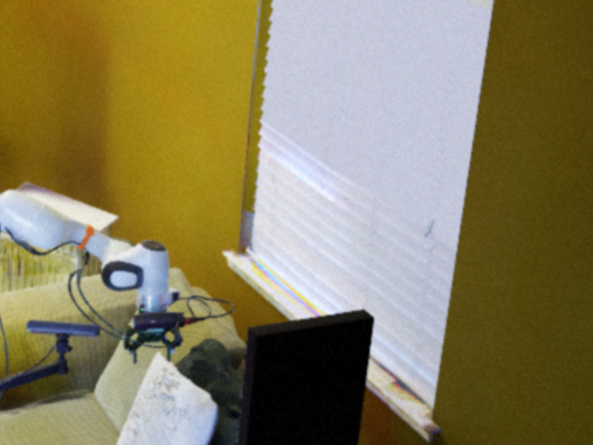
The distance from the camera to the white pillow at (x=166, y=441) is 4.10 m.
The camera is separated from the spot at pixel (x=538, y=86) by 3.64 m.
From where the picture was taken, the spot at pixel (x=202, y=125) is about 5.34 m away.
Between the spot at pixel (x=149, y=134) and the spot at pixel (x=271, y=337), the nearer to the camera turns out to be the spot at pixel (x=271, y=337).
